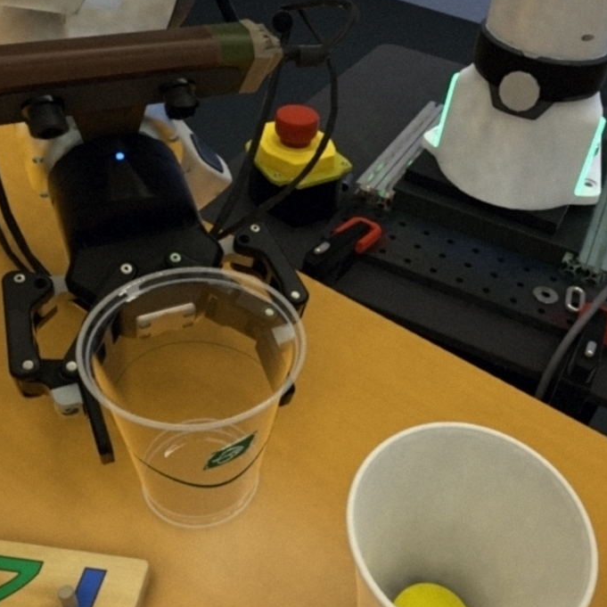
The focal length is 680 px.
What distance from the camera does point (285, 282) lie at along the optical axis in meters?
0.38

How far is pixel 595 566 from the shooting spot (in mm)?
229

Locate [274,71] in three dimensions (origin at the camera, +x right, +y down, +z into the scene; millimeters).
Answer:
(-19, -150, 444)

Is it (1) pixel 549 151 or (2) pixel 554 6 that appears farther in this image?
(1) pixel 549 151

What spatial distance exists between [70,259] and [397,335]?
21.2 cm

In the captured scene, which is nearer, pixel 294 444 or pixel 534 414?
pixel 294 444

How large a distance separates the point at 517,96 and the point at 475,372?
0.884ft

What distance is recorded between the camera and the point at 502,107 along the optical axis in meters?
0.59

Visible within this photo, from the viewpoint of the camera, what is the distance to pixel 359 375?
430 mm

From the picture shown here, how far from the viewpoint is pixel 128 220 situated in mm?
366

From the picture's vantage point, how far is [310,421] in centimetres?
40.1

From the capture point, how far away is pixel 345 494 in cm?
36.7

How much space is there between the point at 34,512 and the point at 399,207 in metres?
0.45

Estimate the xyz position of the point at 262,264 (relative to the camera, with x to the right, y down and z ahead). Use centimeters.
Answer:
(-2.4, -2.3, 40.2)

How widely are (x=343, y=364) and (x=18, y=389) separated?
189mm

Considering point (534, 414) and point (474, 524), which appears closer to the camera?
point (474, 524)

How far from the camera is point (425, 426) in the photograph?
0.27 m
